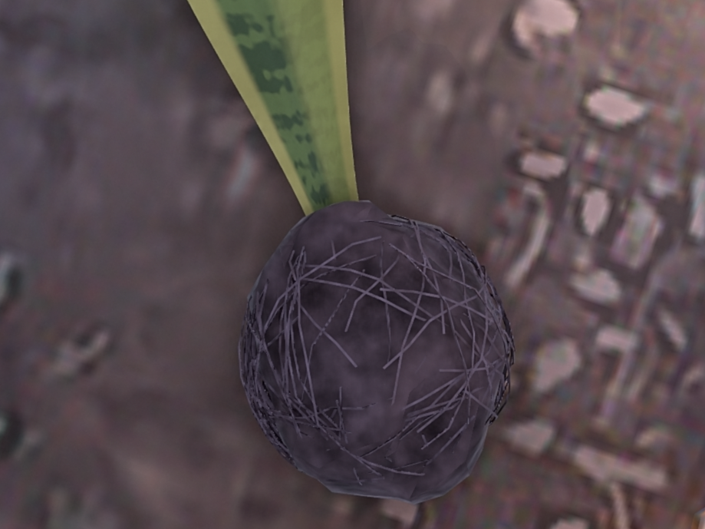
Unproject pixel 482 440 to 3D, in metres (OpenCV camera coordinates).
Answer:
(0.023, 0.031, 0.163)

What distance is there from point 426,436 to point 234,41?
8.3 cm

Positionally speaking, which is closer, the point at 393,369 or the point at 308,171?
the point at 393,369

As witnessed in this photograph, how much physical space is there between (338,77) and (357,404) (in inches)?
2.41

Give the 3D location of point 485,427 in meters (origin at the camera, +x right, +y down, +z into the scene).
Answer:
(0.023, 0.028, 0.162)

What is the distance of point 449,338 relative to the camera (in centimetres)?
15.1

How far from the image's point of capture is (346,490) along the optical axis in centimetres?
16.5

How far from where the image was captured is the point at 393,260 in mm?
155

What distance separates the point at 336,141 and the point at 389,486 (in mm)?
62

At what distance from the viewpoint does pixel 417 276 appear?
15.5 cm

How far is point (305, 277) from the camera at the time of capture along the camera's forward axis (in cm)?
16.0

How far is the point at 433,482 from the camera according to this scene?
15.9cm

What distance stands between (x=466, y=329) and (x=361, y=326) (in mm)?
17

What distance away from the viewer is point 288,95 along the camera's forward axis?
6.99 inches

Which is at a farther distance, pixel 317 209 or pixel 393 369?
pixel 317 209

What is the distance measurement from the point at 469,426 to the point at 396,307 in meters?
0.025

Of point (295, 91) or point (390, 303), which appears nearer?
point (390, 303)

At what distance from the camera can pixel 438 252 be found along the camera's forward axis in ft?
0.539

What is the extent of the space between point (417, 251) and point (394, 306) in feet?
0.044

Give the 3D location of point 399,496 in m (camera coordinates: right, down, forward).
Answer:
(0.008, 0.041, 0.164)

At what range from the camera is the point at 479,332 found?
6.09 inches
